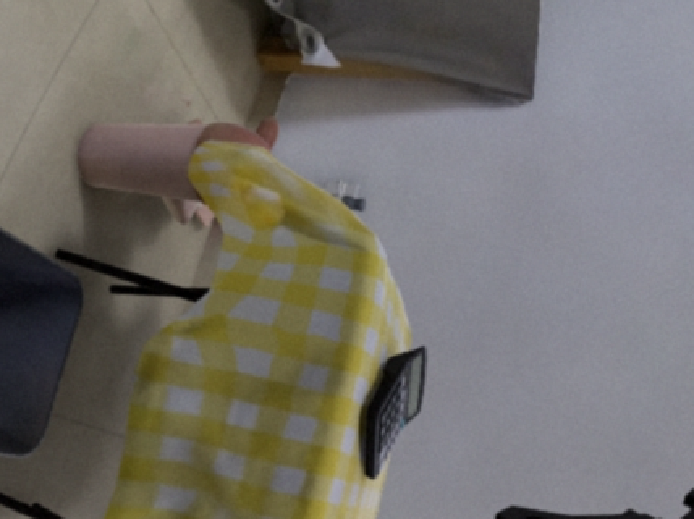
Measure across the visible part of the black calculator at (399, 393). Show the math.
Actual span ≈ 17.0 cm
Edges: (367, 476), (418, 347)
Apparent span = √((418 − 367)² + (476 − 347)²) = 139 px
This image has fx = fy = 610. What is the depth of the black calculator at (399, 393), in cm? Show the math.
Depth = focal length × actual span ÷ apparent span = 610 × 17.0 ÷ 139 = 74.6 cm
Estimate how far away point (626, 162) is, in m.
1.35
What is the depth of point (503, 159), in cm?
143.7
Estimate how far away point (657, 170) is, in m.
1.31
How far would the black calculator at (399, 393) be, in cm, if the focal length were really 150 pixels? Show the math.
Depth = focal length × actual span ÷ apparent span = 150 × 17.0 ÷ 139 = 18.3 cm
